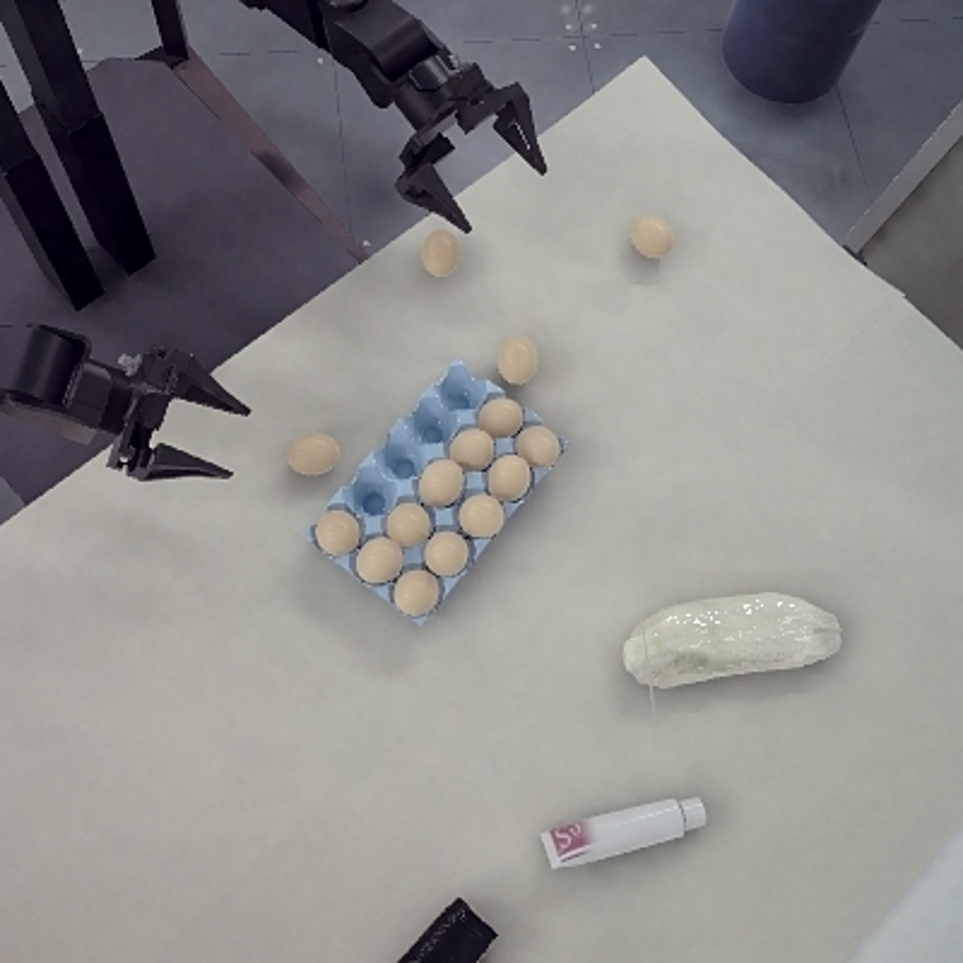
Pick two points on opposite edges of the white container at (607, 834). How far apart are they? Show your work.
Physical size: about 12.5 cm
Endpoints: (547, 850), (683, 816)
Apparent size = sqrt((683 - 547)^2 + (850 - 816)^2) = 140 px
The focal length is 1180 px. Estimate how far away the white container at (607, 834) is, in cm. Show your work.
Distance = focal length * physical size / apparent size = 1180 * 12.5 / 140 = 105.4 cm
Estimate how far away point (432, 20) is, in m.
2.31
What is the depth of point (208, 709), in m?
1.08
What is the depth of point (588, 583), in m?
1.15
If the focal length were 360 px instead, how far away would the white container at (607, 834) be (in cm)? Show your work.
Distance = focal length * physical size / apparent size = 360 * 12.5 / 140 = 32.1 cm
